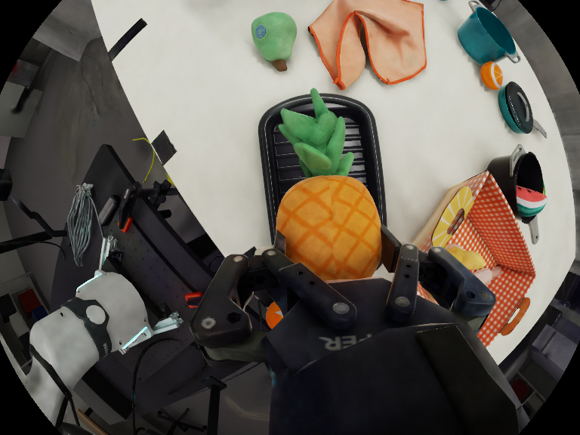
I'd like to know the distance between the orange cloth @ [399, 61] and the pineapple plush toy @ [348, 220]. -> Roughly 30 cm.
I'd like to know the distance between the grey adapter @ [103, 217] and the teal pot @ [470, 51]. -> Roughly 82 cm.
I'd like to know the distance between the green plush toy @ [266, 39] and the orange slice toy @ [488, 75]. -> Roughly 40 cm.
I'd like to know the distance between the point at [291, 109] and the point at [203, 352]. -> Roughly 27 cm.
I'd like to know the distance between the point at [221, 303] and the point at [112, 293]. -> Roughly 37 cm.
I'd like to know the distance between the point at [374, 140] and the point at [99, 103]. -> Roughly 192 cm.
